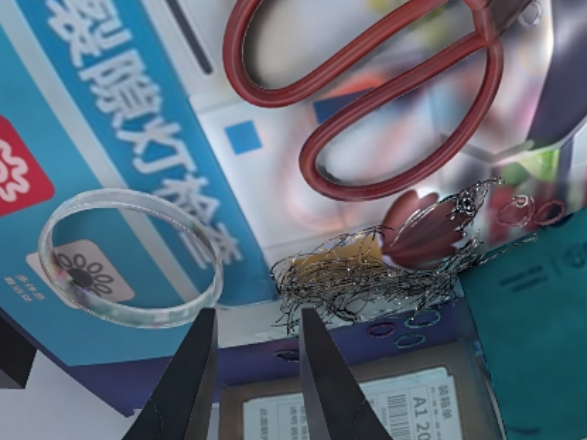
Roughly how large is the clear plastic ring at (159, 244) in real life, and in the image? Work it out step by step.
Real span ≈ 8.4 cm
Edges: (42, 228), (222, 288)
Span in pixels = √((222 − 42)² + (288 − 228)²) = 190 px
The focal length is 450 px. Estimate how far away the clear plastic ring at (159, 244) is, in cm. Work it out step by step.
Distance from the camera = focal length × real span ÷ span in pixels = 450 × 8.4 ÷ 190 = 19.9 cm
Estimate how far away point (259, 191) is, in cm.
17.8
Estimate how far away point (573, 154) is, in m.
0.165
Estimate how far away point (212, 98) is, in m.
0.152
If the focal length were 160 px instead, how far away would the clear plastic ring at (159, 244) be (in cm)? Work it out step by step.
Distance from the camera = focal length × real span ÷ span in pixels = 160 × 8.4 ÷ 190 = 7.1 cm
